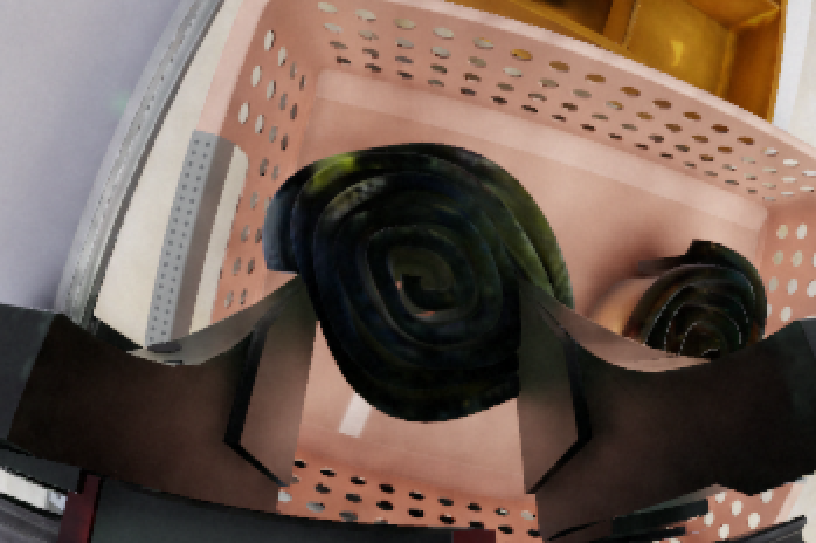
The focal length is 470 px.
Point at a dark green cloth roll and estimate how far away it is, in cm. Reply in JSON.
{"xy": [354, 244], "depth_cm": 13.0}
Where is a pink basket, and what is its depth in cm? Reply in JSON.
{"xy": [653, 193], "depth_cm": 22.1}
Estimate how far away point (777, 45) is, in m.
0.173
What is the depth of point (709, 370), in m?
0.042
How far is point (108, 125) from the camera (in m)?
0.282
